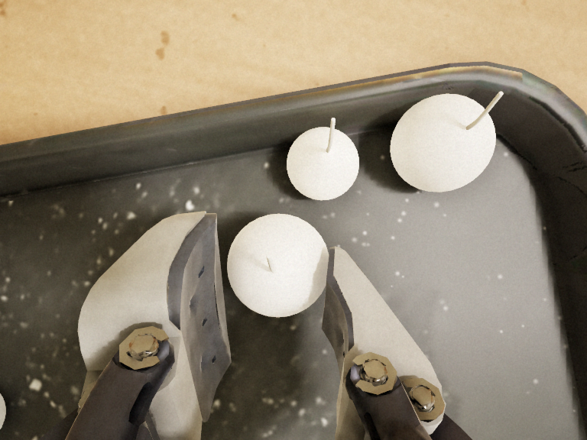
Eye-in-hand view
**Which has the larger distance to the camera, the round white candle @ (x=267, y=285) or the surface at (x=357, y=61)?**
the surface at (x=357, y=61)

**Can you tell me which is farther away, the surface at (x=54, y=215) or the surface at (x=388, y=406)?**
the surface at (x=54, y=215)

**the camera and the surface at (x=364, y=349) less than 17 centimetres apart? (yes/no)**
yes

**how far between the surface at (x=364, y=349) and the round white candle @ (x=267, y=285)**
3.0 centimetres

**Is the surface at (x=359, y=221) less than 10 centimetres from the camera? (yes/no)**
no

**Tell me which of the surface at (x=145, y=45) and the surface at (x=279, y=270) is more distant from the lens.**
the surface at (x=145, y=45)

